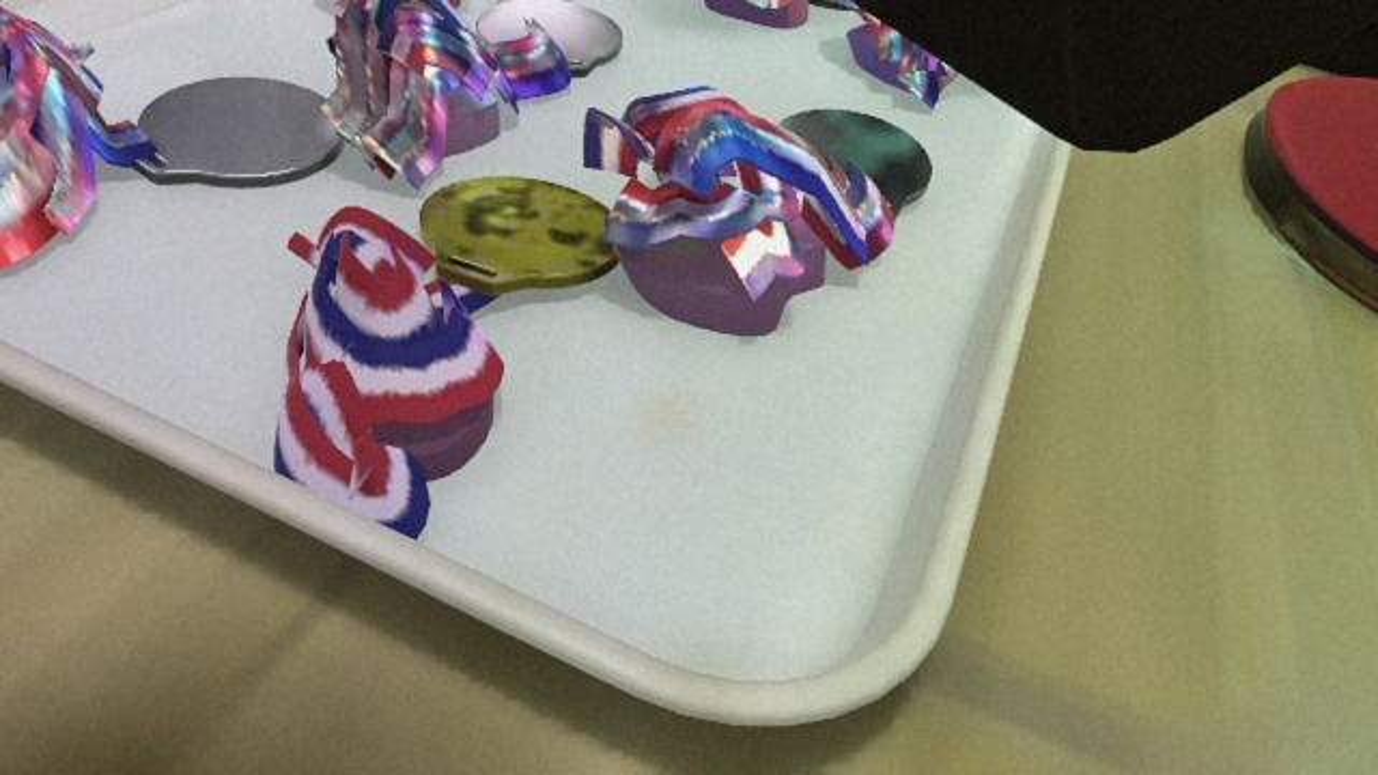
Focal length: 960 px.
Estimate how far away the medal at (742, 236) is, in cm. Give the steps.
Real size ≈ 4.2 cm
Edge pixels: (726, 333), (763, 118)
Size in pixels = √((763 - 726)² + (333 - 118)²) = 218 px
Depth = focal length × real size / size in pixels = 960 × 4.2 / 218 = 18.5 cm
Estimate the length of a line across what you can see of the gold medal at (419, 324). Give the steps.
Real size ≈ 4.1 cm
Edge pixels: (294, 232), (500, 383)
Size in pixels = √((500 - 294)² + (383 - 232)²) = 255 px
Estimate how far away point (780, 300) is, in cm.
18.2
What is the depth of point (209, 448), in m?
0.124
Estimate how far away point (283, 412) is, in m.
0.135
